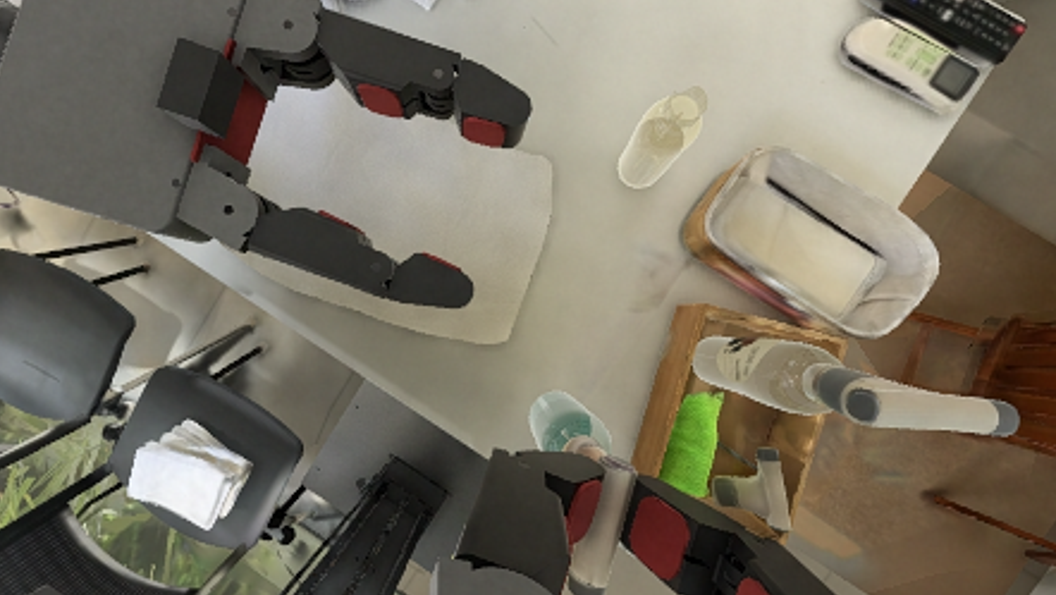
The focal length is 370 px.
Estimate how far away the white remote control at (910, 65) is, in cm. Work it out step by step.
True size ~ 15.2 cm
Edge pixels: (845, 33), (967, 94)
Size in the image = sqrt((967 - 845)**2 + (94 - 33)**2) = 136 px
Distance = focal length * true size / size in the image = 370 * 15.2 / 136 = 41.4 cm
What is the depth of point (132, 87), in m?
0.223
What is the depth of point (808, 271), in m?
0.430
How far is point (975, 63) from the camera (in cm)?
43.8
